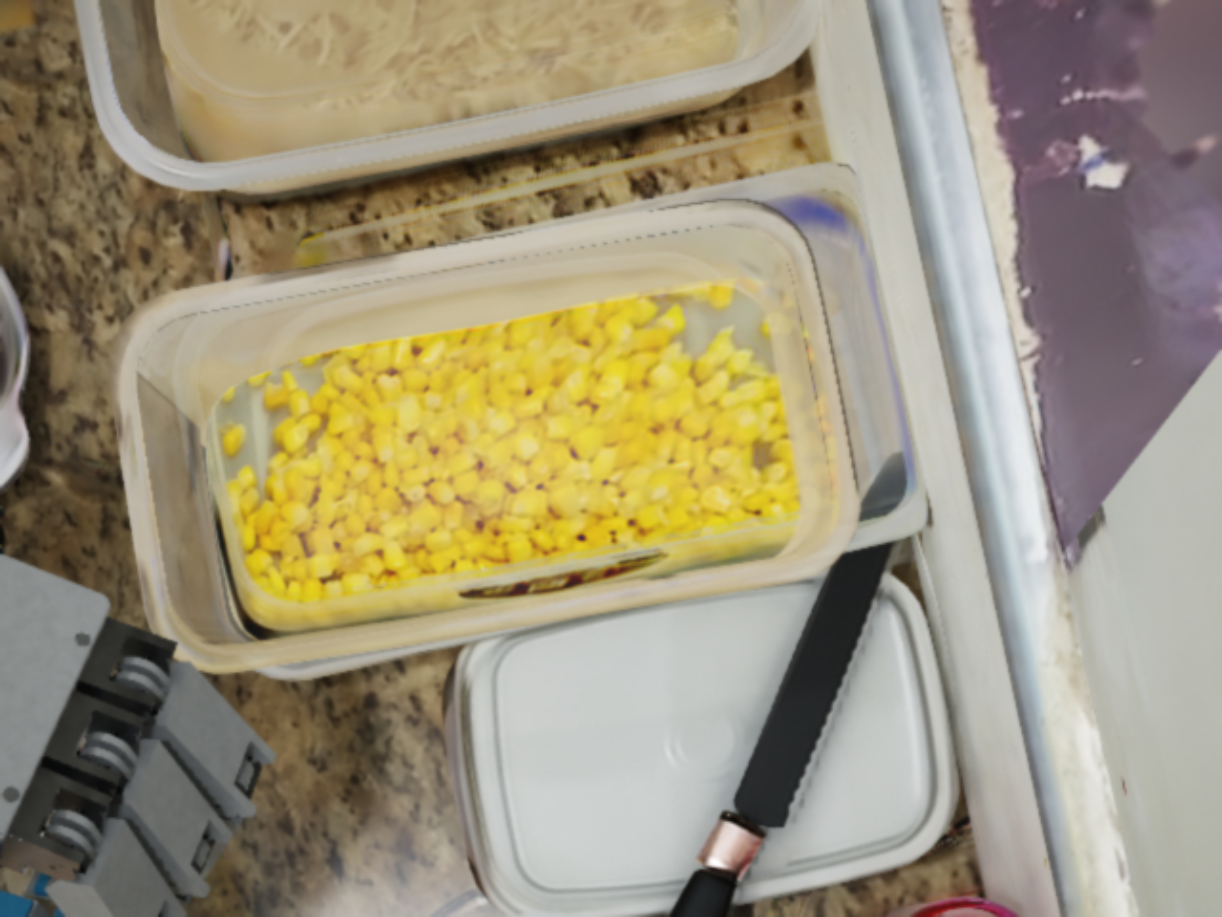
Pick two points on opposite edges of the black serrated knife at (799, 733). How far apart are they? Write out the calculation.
Actual size ~ 2.6 cm
Edge pixels: (765, 718), (822, 744)
Size in the image = sqrt((822 - 765)**2 + (744 - 718)**2) = 63 px
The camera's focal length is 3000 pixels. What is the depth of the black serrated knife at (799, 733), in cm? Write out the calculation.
Distance from the camera = focal length * actual size / size in the image = 3000 * 2.6 / 63 = 123.8 cm
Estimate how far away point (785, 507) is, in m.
1.231
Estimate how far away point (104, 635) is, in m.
1.025
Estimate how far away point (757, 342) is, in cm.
123.9
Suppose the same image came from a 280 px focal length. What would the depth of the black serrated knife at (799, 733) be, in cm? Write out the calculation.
Distance from the camera = focal length * actual size / size in the image = 280 * 2.6 / 63 = 11.6 cm
